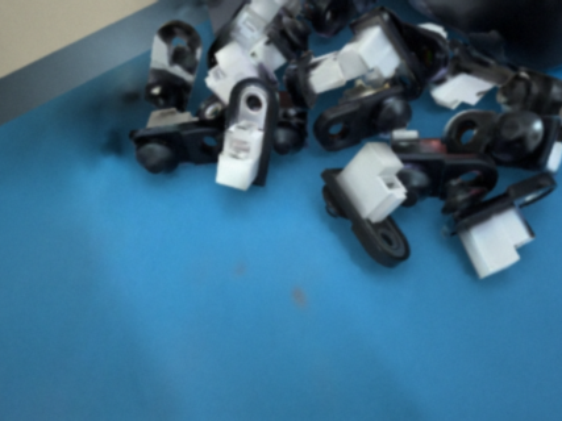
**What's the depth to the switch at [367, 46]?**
7.1 inches

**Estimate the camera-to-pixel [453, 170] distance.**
6.5 inches

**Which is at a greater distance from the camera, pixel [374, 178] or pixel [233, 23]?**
Pixel [233, 23]

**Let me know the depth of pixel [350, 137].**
7.6 inches

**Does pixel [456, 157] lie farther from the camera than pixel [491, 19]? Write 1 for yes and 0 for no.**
0

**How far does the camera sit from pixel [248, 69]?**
7.7 inches

